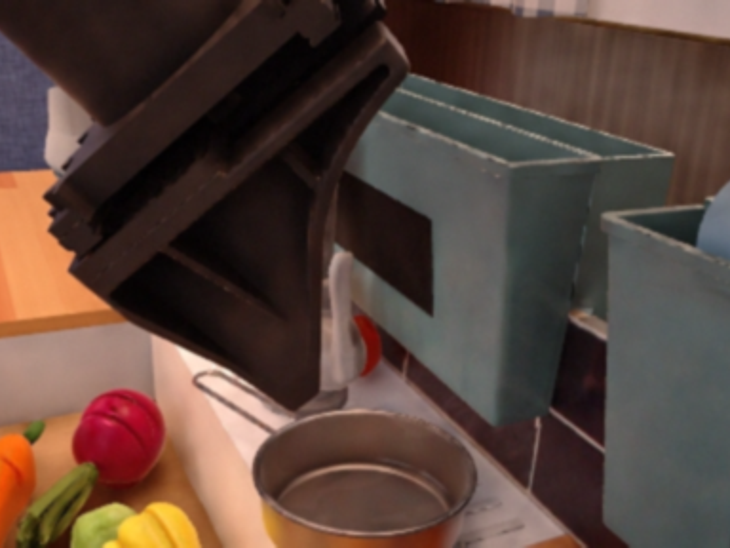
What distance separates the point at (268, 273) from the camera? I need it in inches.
about 9.7 inches

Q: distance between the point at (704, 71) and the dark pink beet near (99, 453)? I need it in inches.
about 15.9 inches

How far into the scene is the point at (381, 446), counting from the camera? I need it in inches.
about 16.4 inches

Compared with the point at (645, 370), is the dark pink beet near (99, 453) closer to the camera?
no

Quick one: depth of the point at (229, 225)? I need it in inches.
about 9.3 inches

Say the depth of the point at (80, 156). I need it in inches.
about 8.8 inches

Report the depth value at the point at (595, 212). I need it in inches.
about 13.5 inches

